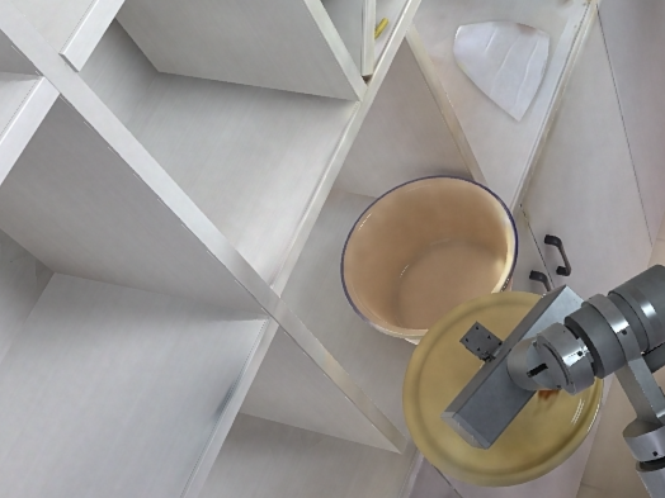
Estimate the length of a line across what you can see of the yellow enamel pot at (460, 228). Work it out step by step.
Actual span: about 23.4 cm
Edge pixels: (347, 298), (507, 208)
Apparent span = sqrt((507 - 347)^2 + (298 - 208)^2) = 184 px
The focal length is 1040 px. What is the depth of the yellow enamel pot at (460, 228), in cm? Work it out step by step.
Depth = focal length * actual span / apparent span = 1040 * 23.4 / 184 = 132.3 cm
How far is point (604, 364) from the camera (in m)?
0.81
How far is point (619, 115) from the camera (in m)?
1.88
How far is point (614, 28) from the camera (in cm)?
176.7
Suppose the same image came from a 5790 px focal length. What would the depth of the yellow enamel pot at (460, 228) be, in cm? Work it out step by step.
Depth = focal length * actual span / apparent span = 5790 * 23.4 / 184 = 736.3 cm
